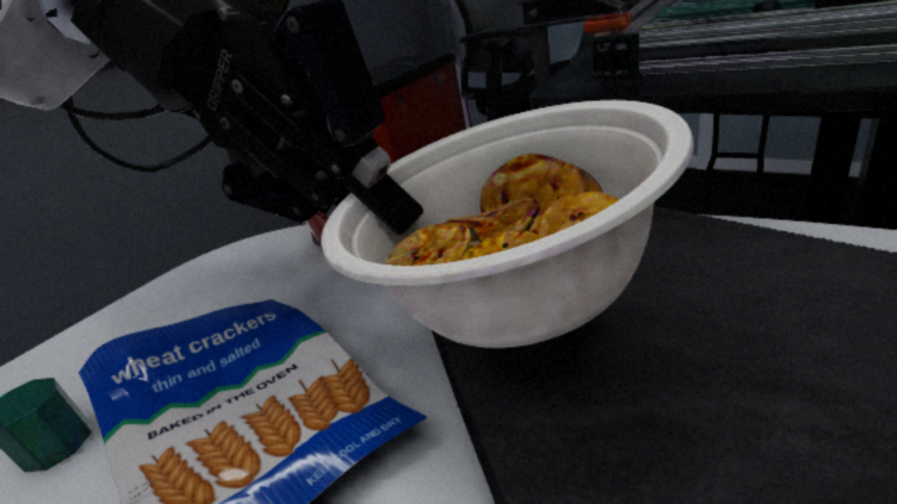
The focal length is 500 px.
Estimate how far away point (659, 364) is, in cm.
27.8
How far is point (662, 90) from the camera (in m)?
0.39
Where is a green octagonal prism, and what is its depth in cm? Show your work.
Pixel: (32, 412)
Edges: (9, 392), (64, 458)
Size in the image = √((64 - 9)² + (458 - 392)²) = 86 px
Real size ≈ 5.2 cm
Depth = focal length × real size / size in the image = 500 × 5.2 / 86 = 30.2 cm
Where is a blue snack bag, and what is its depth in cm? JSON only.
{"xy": [290, 430], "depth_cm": 24.9}
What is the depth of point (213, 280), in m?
0.47
